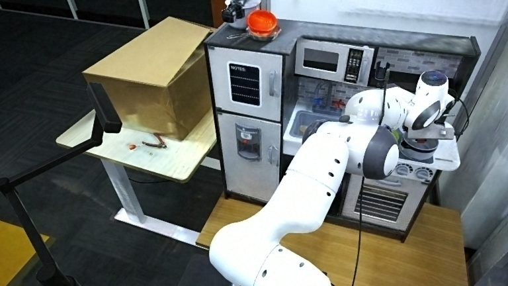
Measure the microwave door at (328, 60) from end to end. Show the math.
Real size ≈ 27.7 cm
Endpoints: (295, 56), (370, 67)
Apparent size = √((370 − 295)² + (67 − 56)²) = 76 px
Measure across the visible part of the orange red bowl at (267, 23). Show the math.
Real size ≈ 10.6 cm
Endpoints: (251, 12), (271, 32)
Apparent size = √((271 − 251)² + (32 − 12)²) = 28 px
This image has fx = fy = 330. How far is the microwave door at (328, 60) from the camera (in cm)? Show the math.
Depth = focal length × real size ÷ apparent size = 330 × 27.7 ÷ 76 = 120.3 cm
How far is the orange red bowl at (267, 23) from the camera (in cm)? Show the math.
Depth = focal length × real size ÷ apparent size = 330 × 10.6 ÷ 28 = 124.9 cm
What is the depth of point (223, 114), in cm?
137.2
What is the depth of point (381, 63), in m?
1.217
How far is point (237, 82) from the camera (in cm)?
123.8
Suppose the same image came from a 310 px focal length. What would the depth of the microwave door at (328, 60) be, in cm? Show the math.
Depth = focal length × real size ÷ apparent size = 310 × 27.7 ÷ 76 = 113.0 cm
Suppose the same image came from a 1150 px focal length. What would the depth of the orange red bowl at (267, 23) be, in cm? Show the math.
Depth = focal length × real size ÷ apparent size = 1150 × 10.6 ÷ 28 = 435.4 cm
